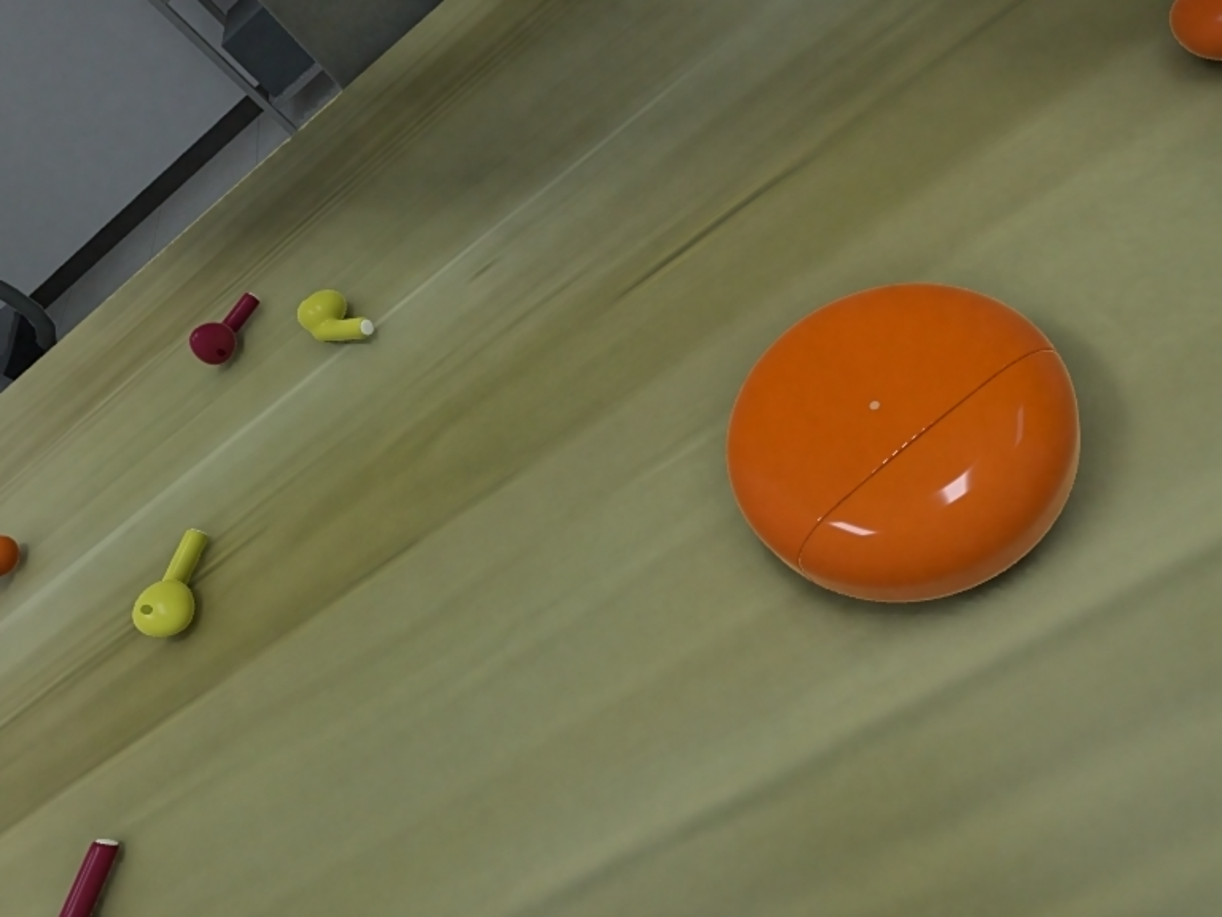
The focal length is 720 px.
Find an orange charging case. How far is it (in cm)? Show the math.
Pixel: (836, 479)
Edges: (903, 283), (903, 601)
Apparent size = 601 - 283 = 318 px
True size: about 4.7 cm
Distance from the camera = focal length * true size / apparent size = 720 * 4.7 / 318 = 10.6 cm
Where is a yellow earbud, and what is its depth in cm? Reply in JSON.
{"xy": [331, 311], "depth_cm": 23.2}
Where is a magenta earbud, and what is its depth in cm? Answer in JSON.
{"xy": [94, 860], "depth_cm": 17.0}
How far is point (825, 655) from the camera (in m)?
0.113
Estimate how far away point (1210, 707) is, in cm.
8.7
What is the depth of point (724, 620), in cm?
12.4
